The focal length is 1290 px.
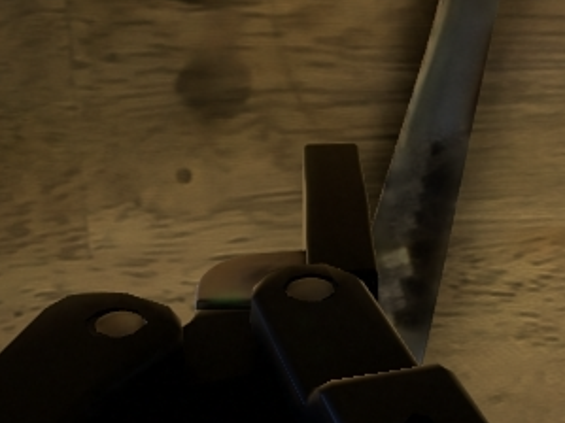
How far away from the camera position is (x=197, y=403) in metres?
0.119

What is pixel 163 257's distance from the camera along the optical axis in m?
0.253

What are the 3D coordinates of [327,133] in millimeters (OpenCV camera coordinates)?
(8, -14, 240)

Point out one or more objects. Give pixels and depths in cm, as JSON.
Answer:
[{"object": "silver fork", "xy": [426, 140], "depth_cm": 23.2}]

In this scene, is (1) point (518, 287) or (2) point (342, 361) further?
(1) point (518, 287)

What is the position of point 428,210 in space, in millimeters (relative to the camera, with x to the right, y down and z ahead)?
(27, 0, 240)

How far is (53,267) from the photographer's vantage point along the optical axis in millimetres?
254

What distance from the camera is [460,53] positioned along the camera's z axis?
0.222 metres

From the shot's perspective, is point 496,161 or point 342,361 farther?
point 496,161

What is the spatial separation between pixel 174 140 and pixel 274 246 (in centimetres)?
2.9

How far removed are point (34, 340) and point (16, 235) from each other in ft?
0.449

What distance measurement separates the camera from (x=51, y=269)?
254mm

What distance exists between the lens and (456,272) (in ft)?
0.837

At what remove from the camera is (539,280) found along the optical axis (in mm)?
256

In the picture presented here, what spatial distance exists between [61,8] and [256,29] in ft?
0.112

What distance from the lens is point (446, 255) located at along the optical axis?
25.3 centimetres

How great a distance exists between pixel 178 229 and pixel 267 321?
0.131 m
